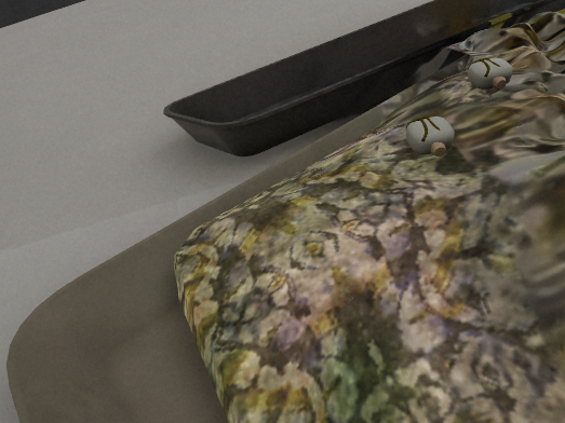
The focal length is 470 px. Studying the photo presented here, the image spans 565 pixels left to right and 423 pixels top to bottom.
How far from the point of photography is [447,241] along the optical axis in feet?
0.415

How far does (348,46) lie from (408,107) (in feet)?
0.334

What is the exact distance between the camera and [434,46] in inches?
9.42

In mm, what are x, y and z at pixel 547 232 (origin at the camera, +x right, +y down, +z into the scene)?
(69, 6, 124)

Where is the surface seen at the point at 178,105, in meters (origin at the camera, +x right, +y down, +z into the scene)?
(-0.056, -0.058, 0.254)

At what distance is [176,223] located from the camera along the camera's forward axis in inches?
6.57

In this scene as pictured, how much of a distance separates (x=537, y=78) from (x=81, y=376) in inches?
7.61

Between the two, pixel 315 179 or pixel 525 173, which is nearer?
pixel 525 173

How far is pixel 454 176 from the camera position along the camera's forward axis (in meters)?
0.147

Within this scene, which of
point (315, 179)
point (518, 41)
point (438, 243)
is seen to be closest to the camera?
point (438, 243)

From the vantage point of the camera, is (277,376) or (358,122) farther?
(358,122)

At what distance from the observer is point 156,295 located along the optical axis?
0.157 m

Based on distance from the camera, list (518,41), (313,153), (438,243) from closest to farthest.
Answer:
(438,243) → (313,153) → (518,41)

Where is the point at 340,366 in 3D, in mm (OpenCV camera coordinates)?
(13, 35, 106)

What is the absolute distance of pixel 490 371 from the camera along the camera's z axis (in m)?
0.100

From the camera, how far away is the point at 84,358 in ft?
0.463

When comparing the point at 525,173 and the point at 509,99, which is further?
the point at 509,99

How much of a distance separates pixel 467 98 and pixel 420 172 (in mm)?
51

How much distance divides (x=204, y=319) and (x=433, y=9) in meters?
0.258

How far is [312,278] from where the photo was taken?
4.90 inches

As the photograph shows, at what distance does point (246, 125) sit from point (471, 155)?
10.0 centimetres

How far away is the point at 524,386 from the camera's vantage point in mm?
96

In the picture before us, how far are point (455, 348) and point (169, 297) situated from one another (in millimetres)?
93
